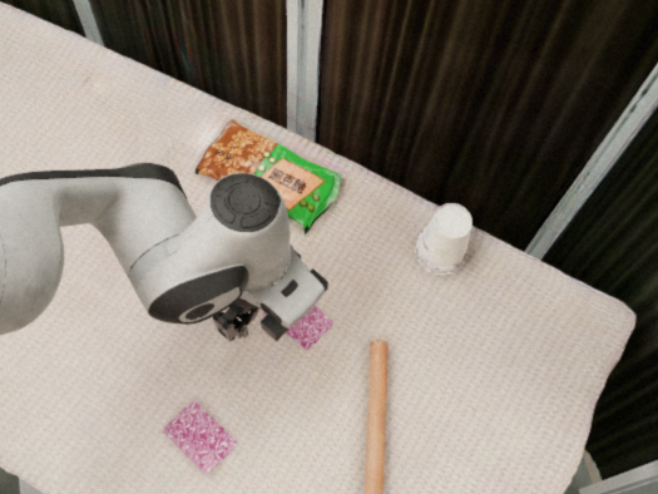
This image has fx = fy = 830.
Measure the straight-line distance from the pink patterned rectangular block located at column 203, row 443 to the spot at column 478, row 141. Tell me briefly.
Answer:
Roughly 0.67 m.
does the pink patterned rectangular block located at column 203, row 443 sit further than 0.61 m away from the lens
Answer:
Yes
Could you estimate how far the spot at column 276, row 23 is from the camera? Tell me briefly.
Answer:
1.22 m, roughly.
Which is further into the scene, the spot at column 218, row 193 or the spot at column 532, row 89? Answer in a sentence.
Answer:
I think the spot at column 532, row 89.
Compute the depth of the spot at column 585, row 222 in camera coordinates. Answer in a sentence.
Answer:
I'd say 1.41 m.
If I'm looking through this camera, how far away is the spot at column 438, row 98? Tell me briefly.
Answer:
Approximately 1.28 m.
